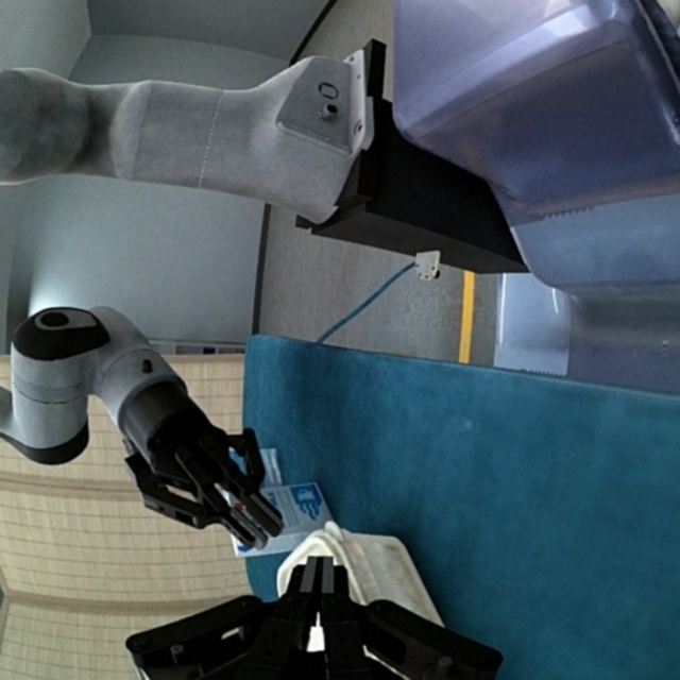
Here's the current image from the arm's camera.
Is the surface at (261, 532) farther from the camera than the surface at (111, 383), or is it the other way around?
the surface at (111, 383)
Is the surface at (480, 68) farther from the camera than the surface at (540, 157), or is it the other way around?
the surface at (540, 157)
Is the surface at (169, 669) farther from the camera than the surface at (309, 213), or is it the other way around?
the surface at (309, 213)
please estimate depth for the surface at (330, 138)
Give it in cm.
approximately 28.0cm
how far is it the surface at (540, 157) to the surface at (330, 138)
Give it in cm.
approximately 18.7cm
